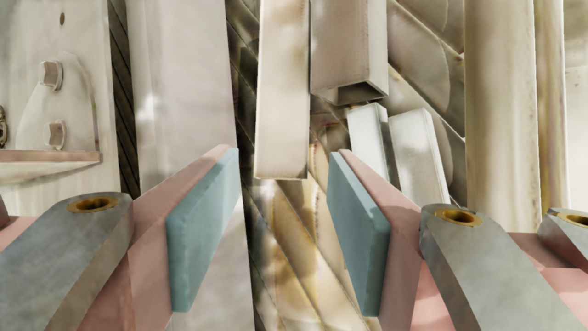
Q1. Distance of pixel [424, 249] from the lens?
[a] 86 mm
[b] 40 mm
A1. b

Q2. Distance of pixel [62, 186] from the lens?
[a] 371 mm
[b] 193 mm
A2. b

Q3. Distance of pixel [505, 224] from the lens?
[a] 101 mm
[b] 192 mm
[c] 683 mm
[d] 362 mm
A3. a

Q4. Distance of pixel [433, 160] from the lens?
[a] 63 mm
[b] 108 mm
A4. b

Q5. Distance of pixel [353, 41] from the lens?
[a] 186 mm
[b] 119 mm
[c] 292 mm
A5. b

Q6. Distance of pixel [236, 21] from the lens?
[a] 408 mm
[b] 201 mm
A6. b

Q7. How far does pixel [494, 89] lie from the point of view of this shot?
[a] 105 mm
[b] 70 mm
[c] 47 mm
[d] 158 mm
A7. a

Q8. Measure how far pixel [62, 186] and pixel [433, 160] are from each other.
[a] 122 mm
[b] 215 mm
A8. b

